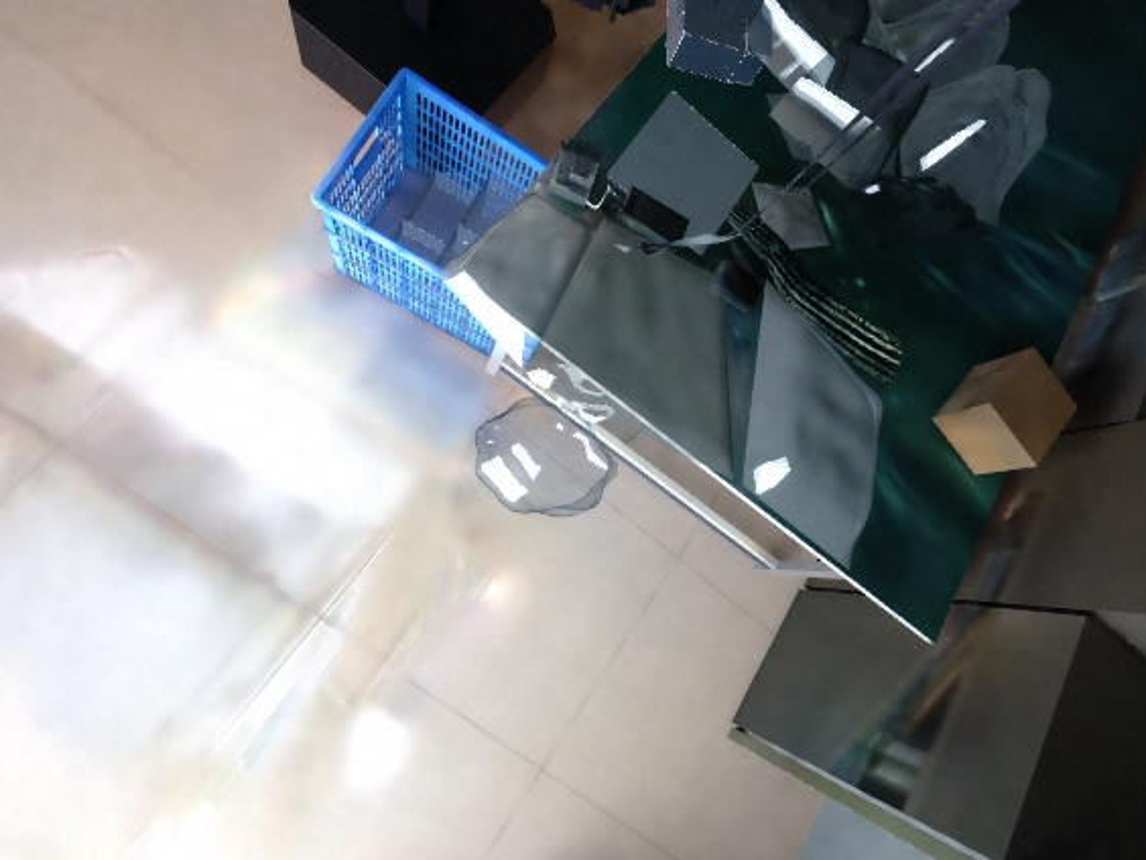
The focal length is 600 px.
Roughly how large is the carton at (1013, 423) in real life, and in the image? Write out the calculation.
True size ≈ 29.9 cm
Edge pixels: (973, 370), (1040, 459)
Size in the image = √((1040 − 973)² + (459 − 370)²) = 111 px
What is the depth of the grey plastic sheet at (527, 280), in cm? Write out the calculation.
True size ≈ 30.8 cm
Edge pixels: (480, 323), (587, 226)
Size in the image = √((587 − 480)² + (323 − 226)²) = 144 px
Distance = focal length × true size ÷ size in the image = 600 × 30.8 ÷ 144 = 128.3 cm
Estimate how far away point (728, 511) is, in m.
2.18
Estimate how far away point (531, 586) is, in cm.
191.4
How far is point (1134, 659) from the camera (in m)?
1.31
